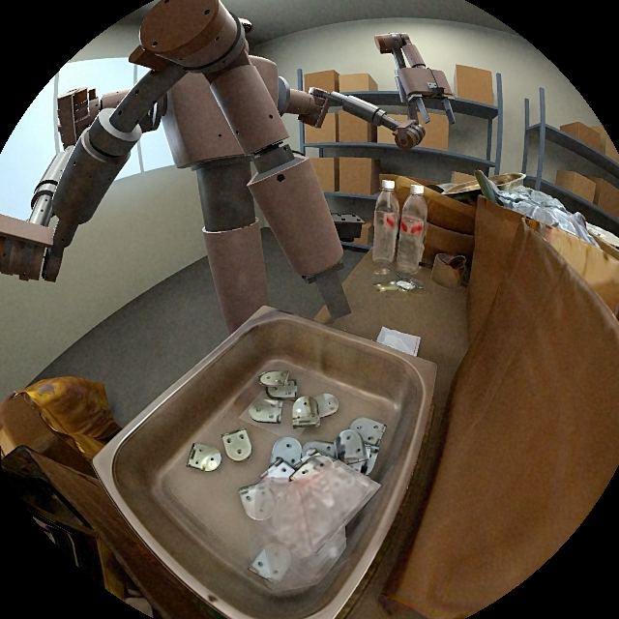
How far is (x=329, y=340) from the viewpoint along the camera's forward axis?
1.004 ft

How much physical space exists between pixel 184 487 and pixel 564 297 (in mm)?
350

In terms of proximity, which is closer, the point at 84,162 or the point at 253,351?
the point at 84,162

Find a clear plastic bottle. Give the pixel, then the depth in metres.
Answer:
(386, 203), 0.528 metres

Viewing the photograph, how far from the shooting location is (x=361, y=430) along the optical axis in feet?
0.829

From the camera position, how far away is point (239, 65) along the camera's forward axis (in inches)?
4.58

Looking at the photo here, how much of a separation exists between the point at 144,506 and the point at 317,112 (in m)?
1.053

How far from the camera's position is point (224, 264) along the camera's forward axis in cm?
64.6

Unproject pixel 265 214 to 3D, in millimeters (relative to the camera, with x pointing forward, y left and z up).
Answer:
(157, 31, 67)

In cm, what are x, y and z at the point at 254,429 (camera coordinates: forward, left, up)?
(26.3, 6.7, -14.8)

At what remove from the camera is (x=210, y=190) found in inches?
20.88

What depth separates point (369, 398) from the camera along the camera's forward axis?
29.5cm

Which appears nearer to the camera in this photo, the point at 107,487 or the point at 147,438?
the point at 107,487

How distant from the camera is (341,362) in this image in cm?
31.1

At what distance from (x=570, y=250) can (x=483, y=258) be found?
0.170 m

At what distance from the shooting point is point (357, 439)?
0.766 feet

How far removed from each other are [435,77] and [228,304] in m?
0.925

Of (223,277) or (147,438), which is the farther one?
(223,277)

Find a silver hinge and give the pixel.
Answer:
[249,505]

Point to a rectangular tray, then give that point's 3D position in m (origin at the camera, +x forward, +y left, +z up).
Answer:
[378,387], at (0.294, -0.091, -0.102)
